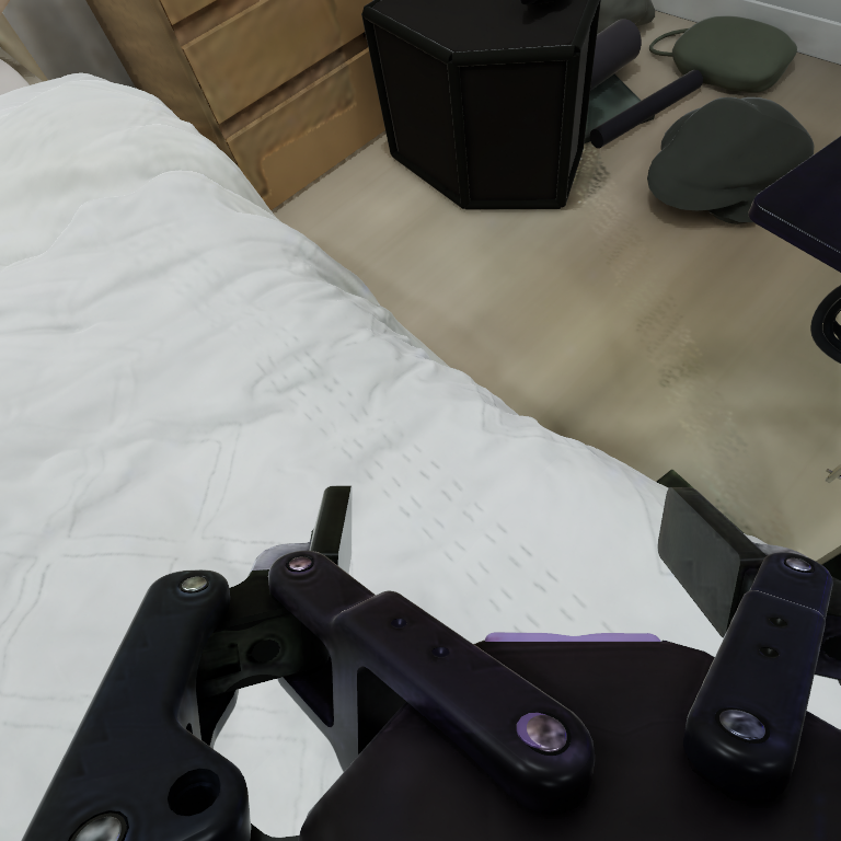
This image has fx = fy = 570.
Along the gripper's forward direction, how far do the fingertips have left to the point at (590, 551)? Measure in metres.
approximately 0.195 m
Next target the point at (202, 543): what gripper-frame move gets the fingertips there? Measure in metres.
left by 0.185 m, down by 0.154 m, forward by 0.241 m
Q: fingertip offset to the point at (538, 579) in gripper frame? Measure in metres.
right by 0.066 m, down by 0.156 m, forward by 0.187 m
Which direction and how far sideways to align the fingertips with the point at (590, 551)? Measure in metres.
right by 0.104 m
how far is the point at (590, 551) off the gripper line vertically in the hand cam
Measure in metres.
down by 0.139 m
